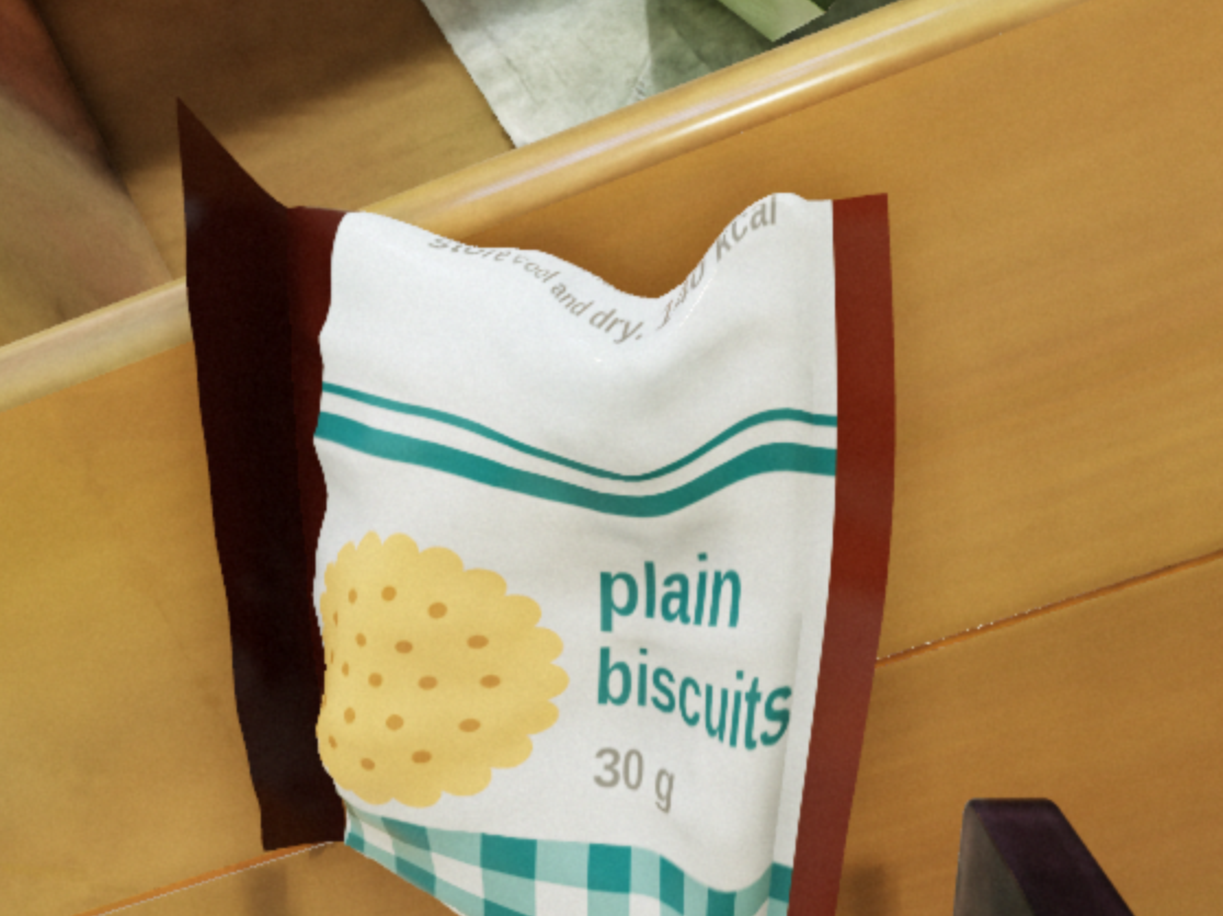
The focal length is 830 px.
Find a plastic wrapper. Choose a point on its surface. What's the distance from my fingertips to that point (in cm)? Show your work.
Where the fingertips would meet: pixel (489, 778), depth ≈ 8.6 cm
Plastic wrapper: pixel (592, 535), depth ≈ 9.0 cm
Forward = object depth − fingertip depth = 9.0 − 8.6 = 0.4 cm
Right of the fingertips ≈ 1.1 cm
Down from the fingertips ≈ -2.4 cm
Straight-line distance = √(forward² + right² + down²) = √(0.4² + 1.1² + (-2.4)²) = 2.7 cm
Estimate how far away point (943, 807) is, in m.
0.129
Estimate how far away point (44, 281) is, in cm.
28.4
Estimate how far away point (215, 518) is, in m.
0.097
